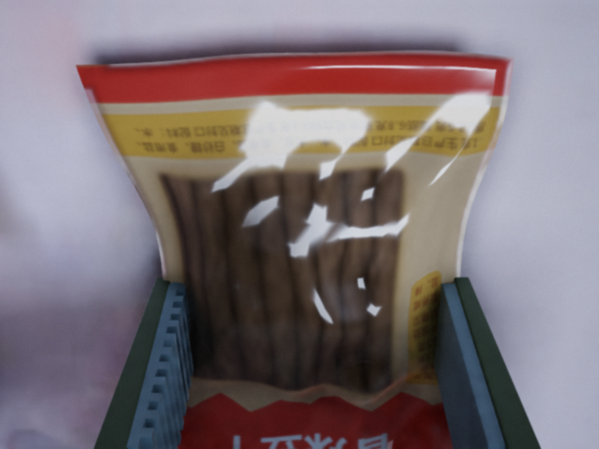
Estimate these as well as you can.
The distance from the camera to the surface at <230, 422> is 16.5 centimetres.
Measured from the camera, the surface at <48, 282> sits behind the surface at <443, 392> by 2.3 centimetres.
From where the picture was taken, the surface at <470, 344> is about 13.3 centimetres away.
The camera sees the surface at <49, 414> at a depth of 18.9 centimetres.
